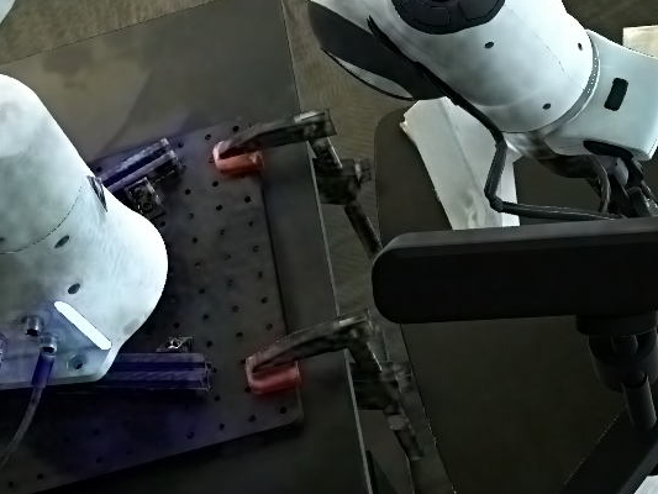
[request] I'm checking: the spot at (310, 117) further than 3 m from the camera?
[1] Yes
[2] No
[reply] [2] No
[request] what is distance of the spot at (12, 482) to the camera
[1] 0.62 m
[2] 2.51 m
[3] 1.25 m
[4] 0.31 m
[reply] [3] 1.25 m
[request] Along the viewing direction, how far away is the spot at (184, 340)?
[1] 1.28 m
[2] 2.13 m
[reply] [1] 1.28 m
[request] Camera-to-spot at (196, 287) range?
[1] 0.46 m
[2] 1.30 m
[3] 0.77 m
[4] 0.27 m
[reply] [2] 1.30 m
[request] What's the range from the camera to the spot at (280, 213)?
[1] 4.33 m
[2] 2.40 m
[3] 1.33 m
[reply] [3] 1.33 m
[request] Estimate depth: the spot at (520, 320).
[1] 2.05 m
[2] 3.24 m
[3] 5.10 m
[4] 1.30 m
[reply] [4] 1.30 m
